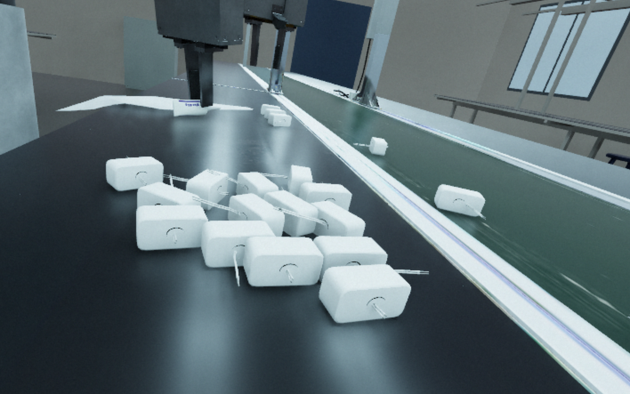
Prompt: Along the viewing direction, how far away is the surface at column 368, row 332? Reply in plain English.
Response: About 16.3 centimeters from the camera.

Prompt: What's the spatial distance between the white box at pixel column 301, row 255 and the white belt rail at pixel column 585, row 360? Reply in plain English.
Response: My estimate is 13.9 centimeters.

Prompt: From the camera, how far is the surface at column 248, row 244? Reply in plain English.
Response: Looks like 17.6 centimeters.

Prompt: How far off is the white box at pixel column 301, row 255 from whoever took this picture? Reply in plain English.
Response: Estimated at 17.5 centimeters.

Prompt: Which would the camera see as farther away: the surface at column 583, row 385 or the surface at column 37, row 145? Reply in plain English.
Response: The surface at column 37, row 145 is the farther one.

